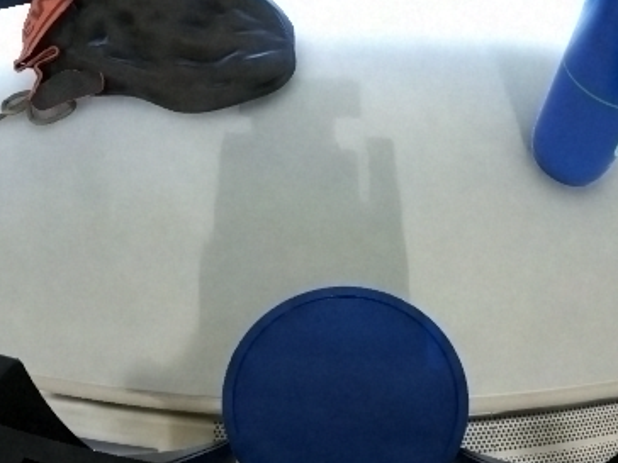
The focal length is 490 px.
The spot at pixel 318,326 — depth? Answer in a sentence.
From the lens, the spot at pixel 318,326 is about 161 millimetres away.

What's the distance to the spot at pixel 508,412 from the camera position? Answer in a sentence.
The camera is separated from the spot at pixel 508,412 by 424 millimetres.

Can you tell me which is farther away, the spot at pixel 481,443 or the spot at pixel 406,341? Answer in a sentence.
In terms of distance to the camera, between the spot at pixel 481,443 and the spot at pixel 406,341 the larger belongs to the spot at pixel 481,443.

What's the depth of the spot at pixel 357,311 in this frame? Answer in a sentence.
From the lens, the spot at pixel 357,311 is about 163 millimetres away.

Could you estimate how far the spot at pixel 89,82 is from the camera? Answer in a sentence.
From the viewpoint of this photo, the spot at pixel 89,82 is 411 millimetres away.

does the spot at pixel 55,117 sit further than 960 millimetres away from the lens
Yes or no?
No.

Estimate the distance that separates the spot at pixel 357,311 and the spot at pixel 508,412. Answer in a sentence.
The spot at pixel 357,311 and the spot at pixel 508,412 sit about 348 millimetres from each other.

